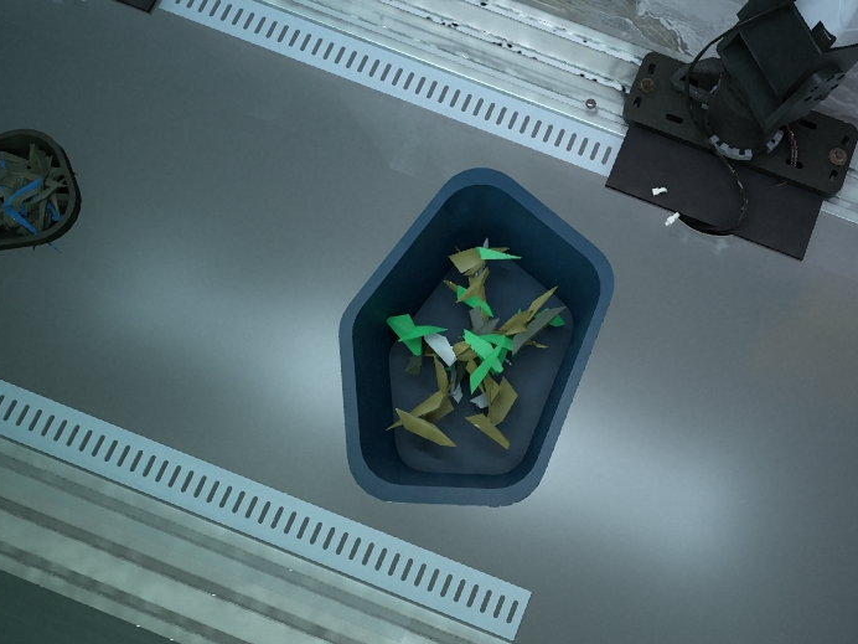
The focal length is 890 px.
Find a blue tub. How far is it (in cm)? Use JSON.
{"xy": [450, 300], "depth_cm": 73.5}
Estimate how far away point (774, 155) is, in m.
0.77
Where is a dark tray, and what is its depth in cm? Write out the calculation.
Position in the image: (20, 206)
Opposite edges: (12, 249), (16, 129)
Apparent size = sqrt((16 - 12)**2 + (249 - 129)**2) = 120 px
Actual size ~ 10.2 cm
Distance = focal length * actual size / apparent size = 890 * 10.2 / 120 = 75.7 cm
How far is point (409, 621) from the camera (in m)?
0.69
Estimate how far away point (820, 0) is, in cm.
61.6
